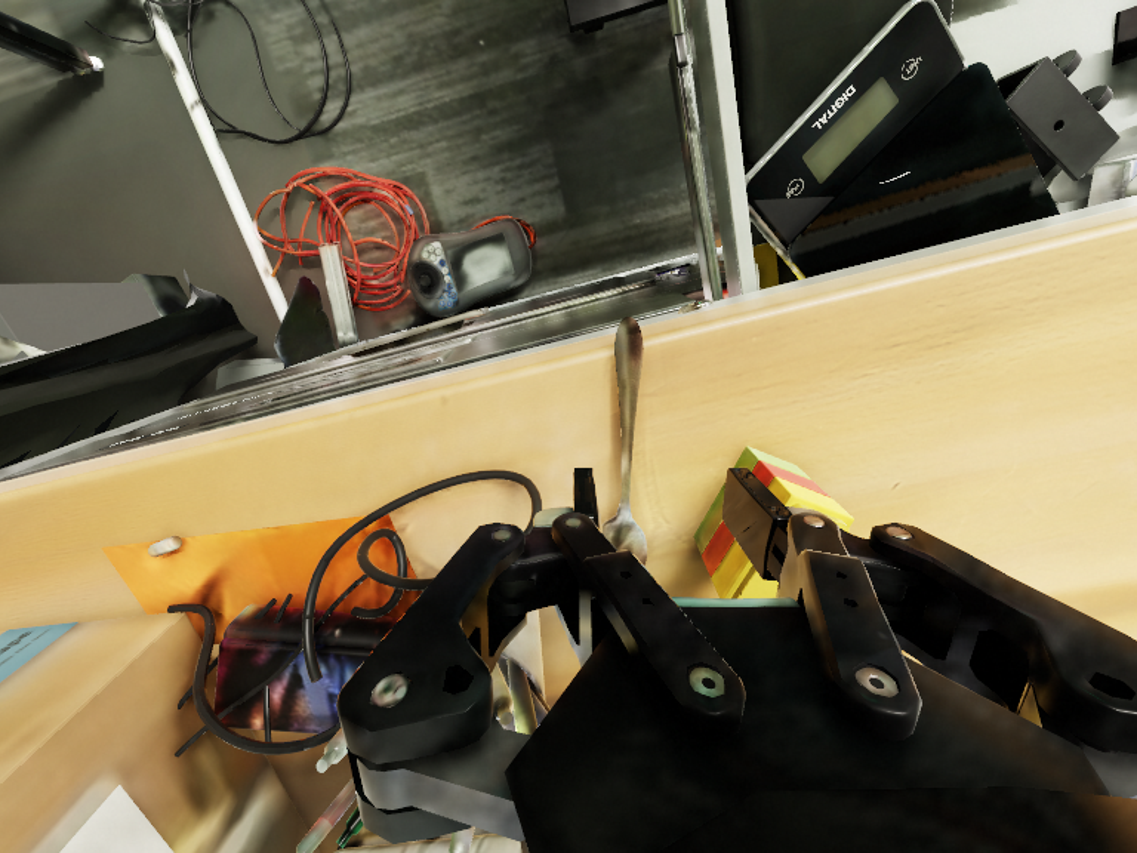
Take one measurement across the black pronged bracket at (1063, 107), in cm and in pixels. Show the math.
Actual size ≈ 7.9 cm
Opposite edges: (1040, 59), (1092, 165)
Apparent size = √((1092 - 1040)² + (165 - 59)²) = 118 px
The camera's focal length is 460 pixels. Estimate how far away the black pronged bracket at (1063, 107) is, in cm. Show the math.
Distance from the camera = focal length × actual size / apparent size = 460 × 7.9 / 118 = 30.8 cm
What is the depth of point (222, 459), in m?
0.270
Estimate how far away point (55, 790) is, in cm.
22.5
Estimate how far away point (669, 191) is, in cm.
104.9
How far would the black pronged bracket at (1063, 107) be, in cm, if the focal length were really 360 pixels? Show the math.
Distance from the camera = focal length × actual size / apparent size = 360 × 7.9 / 118 = 24.1 cm
